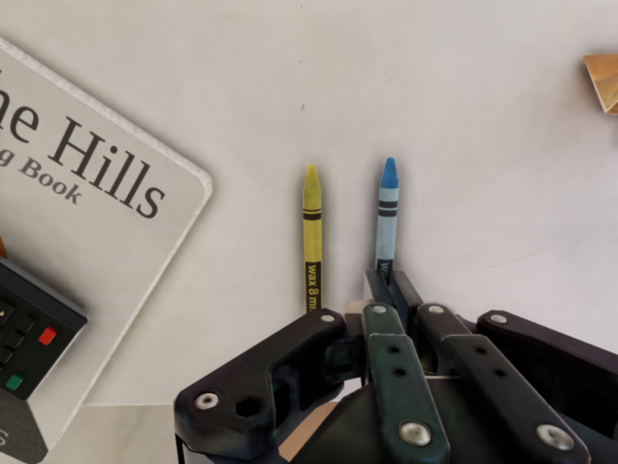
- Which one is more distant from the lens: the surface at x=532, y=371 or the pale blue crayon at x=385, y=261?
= pale blue crayon at x=385, y=261
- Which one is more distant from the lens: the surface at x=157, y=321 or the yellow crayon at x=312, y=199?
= surface at x=157, y=321
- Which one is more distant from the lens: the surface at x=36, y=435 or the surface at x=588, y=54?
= surface at x=36, y=435
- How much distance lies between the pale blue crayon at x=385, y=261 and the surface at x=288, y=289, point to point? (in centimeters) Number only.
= 4.9
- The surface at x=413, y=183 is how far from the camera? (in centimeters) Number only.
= 16.2
